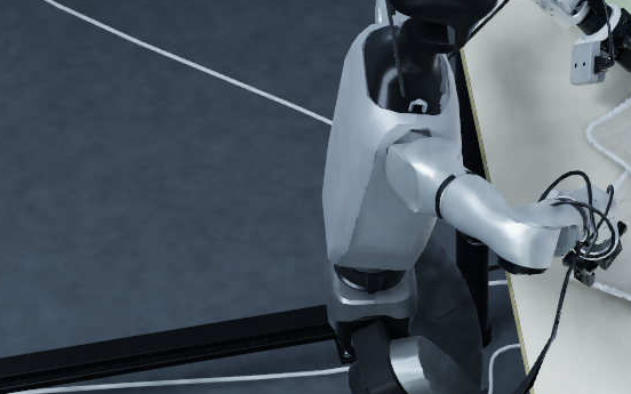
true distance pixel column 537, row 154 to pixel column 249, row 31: 142 centimeters
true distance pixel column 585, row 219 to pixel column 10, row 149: 182 centimeters
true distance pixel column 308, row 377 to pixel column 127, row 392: 28 centimeters
